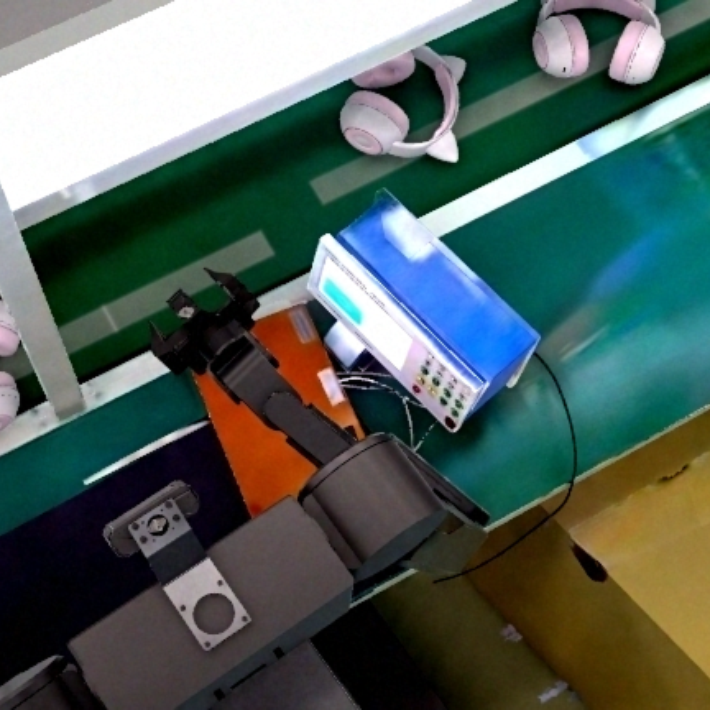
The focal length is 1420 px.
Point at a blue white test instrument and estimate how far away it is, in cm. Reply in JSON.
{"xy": [467, 349], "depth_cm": 180.0}
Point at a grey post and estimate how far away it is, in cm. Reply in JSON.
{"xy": [45, 347], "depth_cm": 172.4}
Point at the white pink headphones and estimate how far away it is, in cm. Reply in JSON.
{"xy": [562, 58], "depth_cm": 211.0}
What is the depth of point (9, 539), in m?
1.870
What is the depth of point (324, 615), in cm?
141.2
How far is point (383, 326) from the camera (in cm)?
186.6
